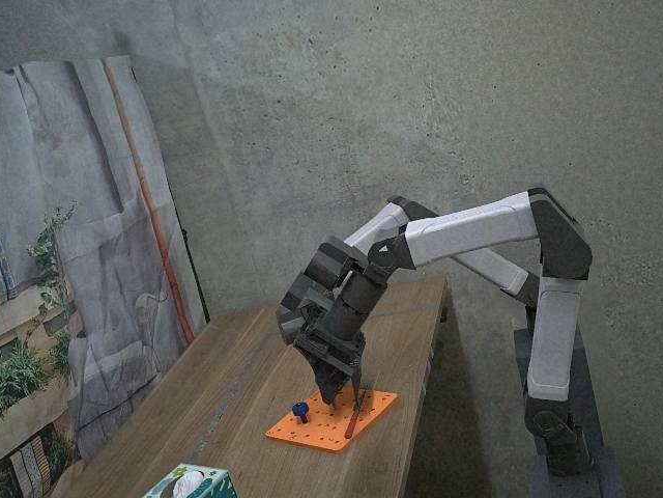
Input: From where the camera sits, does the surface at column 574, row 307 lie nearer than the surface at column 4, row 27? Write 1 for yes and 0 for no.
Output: 1
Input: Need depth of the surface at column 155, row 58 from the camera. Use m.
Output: It's 2.22 meters away.
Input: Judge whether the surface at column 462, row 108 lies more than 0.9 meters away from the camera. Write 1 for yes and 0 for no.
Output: 1
